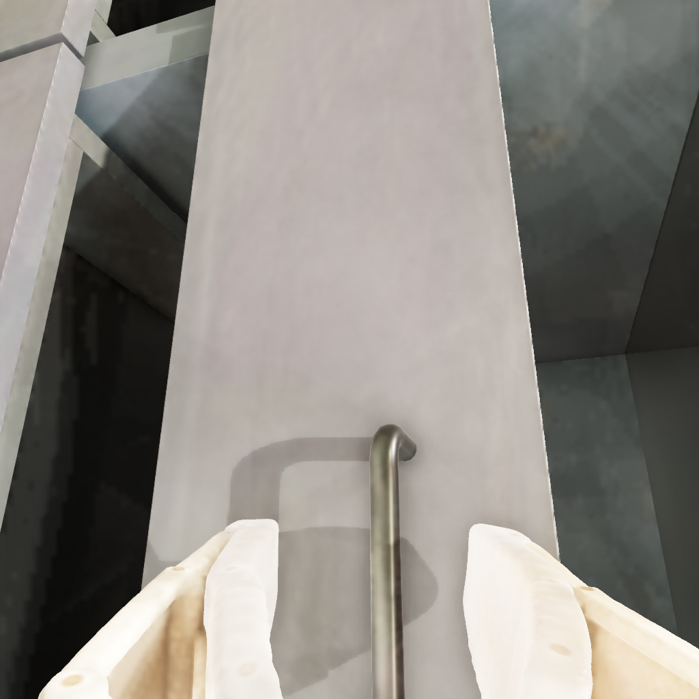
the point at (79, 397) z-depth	44.9 cm.
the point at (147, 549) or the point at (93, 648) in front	The point at (93, 648).
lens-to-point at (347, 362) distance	20.8 cm.
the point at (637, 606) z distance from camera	64.5 cm.
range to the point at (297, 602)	18.3 cm.
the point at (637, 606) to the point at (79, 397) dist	60.6 cm.
